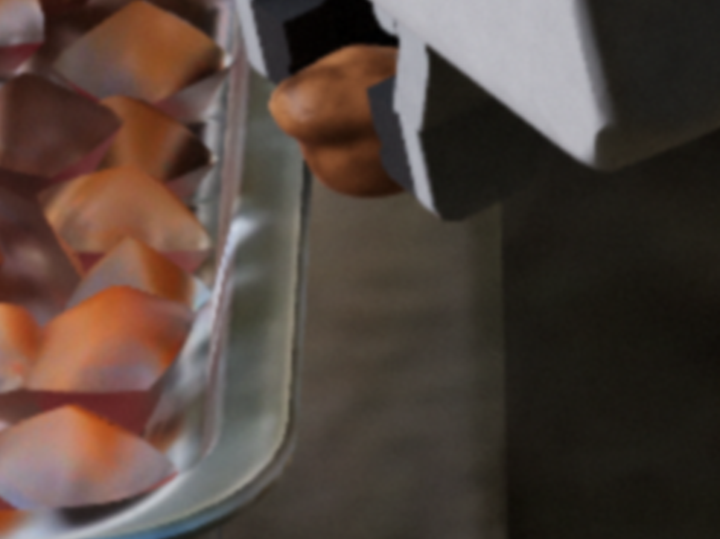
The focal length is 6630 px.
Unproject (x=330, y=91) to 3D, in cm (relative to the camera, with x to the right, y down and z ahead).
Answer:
(-0.4, -2.5, 93.9)

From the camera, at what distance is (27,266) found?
3.404 ft

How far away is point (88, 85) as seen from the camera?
109.1 centimetres

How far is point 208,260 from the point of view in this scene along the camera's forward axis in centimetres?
105.0

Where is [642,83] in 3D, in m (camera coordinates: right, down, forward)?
(0.036, -0.024, 0.837)

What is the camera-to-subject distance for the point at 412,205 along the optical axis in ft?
4.323

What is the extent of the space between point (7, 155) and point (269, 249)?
0.051 m

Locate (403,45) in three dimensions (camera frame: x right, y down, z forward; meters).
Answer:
(0.006, -0.031, 0.906)

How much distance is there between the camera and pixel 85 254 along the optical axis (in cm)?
103.0

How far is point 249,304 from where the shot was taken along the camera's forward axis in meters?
1.007

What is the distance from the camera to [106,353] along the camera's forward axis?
99.5cm

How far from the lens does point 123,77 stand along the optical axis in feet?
3.567

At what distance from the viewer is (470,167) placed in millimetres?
928

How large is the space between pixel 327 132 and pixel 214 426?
60 mm
